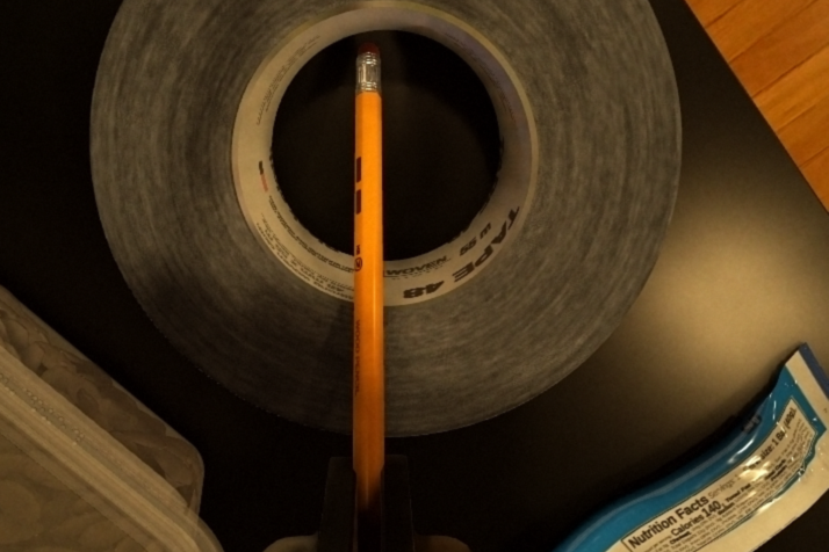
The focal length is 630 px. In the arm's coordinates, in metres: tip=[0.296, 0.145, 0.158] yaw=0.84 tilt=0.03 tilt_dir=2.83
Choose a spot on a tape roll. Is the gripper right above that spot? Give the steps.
Tape roll: at (245, 20)
Going straight down, the gripper lands at: (376, 377)
Offset right in the image ≈ -0.032 m
Offset up in the image ≈ 0.116 m
Image right, in the arm's axes = (cos(yaw), sin(yaw)) = (cos(0.84), sin(0.84)) = (0.667, 0.745)
Image up, in the arm's axes = (-sin(yaw), cos(yaw)) = (-0.745, 0.667)
Move = offset right × image right + offset up × image up = -0.032 × (0.667, 0.745) + 0.116 × (-0.745, 0.667) = (-0.108, 0.054) m
Goal = tip + move = (0.296, 0.145) + (-0.108, 0.054) = (0.188, 0.199) m
Distance to move = √((-0.108)² + 0.054²) = 0.121 m
Lined up (within 0.02 m)? 0.121 ≥ 0.02, so no
